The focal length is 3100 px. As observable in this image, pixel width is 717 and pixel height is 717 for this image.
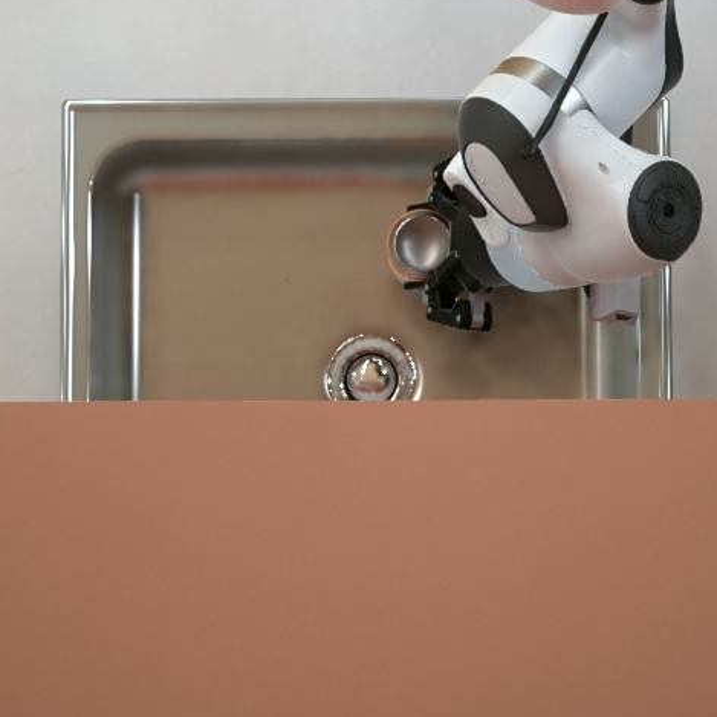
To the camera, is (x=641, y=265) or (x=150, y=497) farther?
(x=641, y=265)

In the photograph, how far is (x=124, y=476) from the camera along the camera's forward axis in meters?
1.490

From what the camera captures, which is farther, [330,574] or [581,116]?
[581,116]

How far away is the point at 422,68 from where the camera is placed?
8.043 feet

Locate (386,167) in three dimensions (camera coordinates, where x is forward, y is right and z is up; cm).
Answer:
(254.7, 2.3, 15.7)

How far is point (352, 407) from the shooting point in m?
1.487

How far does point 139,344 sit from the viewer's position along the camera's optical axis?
100.37 inches

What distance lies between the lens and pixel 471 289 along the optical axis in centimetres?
234.5

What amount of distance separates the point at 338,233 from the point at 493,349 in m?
0.159

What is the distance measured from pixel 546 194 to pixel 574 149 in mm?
38

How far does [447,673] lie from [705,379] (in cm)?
97.8

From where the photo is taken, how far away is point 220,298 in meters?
2.554

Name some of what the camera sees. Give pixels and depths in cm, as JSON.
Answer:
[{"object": "sink strainer", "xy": [364, 373], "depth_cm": 254.7}]

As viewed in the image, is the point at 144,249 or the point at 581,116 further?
the point at 144,249

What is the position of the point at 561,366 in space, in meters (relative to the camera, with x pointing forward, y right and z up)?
(2.540, 0.166, -0.006)

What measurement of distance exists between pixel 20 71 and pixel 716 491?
1.114 metres

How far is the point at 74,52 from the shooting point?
96.90 inches

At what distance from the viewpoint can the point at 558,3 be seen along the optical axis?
196.1 centimetres
